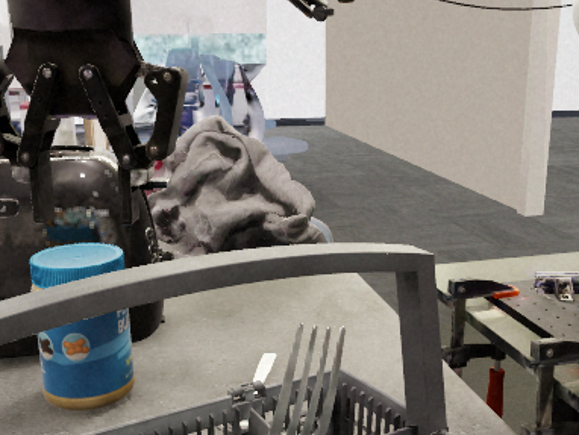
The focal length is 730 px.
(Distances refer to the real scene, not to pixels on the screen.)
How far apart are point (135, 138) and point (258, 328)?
32.6cm

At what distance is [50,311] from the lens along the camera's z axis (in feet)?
0.781

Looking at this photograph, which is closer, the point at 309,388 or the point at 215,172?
the point at 309,388

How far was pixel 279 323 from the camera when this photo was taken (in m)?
0.778

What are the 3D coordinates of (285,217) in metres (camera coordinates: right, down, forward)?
(-0.004, 0.001, 0.997)

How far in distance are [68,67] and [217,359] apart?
328mm

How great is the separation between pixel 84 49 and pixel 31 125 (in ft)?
0.192

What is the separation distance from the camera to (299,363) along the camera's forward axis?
68.3 cm

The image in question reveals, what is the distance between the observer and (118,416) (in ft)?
1.950

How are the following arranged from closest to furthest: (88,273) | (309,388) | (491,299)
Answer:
(309,388) → (88,273) → (491,299)

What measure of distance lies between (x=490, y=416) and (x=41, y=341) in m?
0.368

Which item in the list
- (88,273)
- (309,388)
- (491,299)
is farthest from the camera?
(491,299)

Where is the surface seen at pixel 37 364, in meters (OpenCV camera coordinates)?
(-0.235, 0.139, 0.692)

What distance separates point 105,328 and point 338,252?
0.352m

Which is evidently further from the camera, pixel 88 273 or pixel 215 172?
pixel 215 172

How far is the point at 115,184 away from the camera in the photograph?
0.714 m

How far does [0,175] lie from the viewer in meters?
0.682

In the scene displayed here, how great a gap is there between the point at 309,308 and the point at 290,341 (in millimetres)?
94

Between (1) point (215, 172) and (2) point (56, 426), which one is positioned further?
(1) point (215, 172)

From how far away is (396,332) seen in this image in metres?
0.748

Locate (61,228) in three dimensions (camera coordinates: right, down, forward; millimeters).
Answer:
(-210, 11, 688)

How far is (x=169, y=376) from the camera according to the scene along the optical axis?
0.661 meters

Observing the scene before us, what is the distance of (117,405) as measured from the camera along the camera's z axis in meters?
0.612
